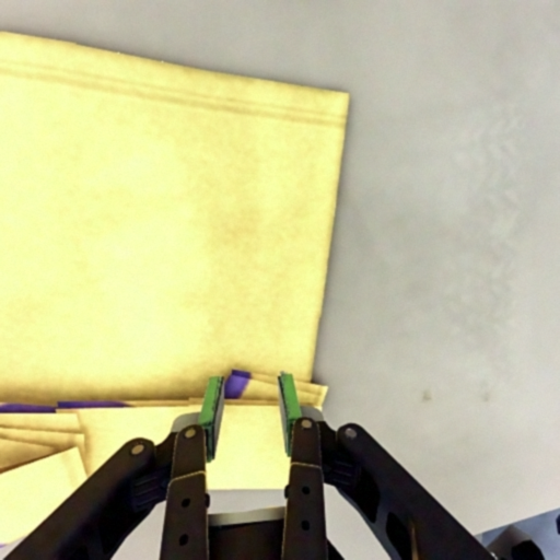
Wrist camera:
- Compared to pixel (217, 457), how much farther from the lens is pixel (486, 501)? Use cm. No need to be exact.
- 7 cm
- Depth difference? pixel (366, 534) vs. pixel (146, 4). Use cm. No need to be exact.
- 10 cm
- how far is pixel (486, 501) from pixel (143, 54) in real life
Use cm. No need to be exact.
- 47 cm
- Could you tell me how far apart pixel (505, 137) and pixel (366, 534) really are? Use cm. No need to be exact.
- 37 cm
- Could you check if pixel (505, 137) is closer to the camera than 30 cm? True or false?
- True
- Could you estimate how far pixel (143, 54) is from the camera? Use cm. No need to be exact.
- 13 cm
